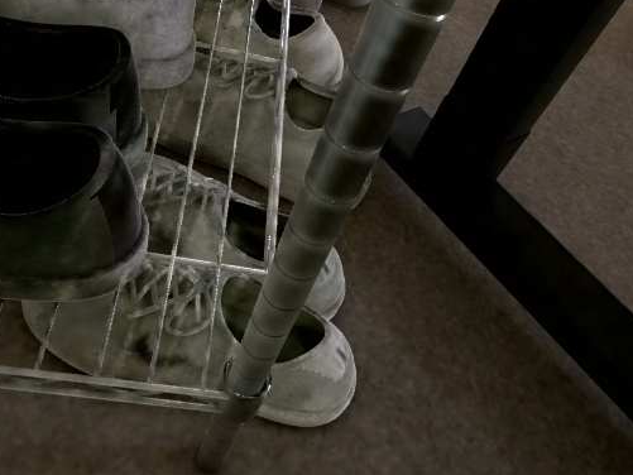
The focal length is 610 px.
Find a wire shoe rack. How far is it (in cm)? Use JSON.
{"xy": [392, 29], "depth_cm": 16.4}
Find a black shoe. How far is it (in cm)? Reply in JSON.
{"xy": [54, 183], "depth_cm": 37.2}
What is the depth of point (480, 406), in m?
0.568
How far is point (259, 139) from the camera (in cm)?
62.5
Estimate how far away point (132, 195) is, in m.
0.344
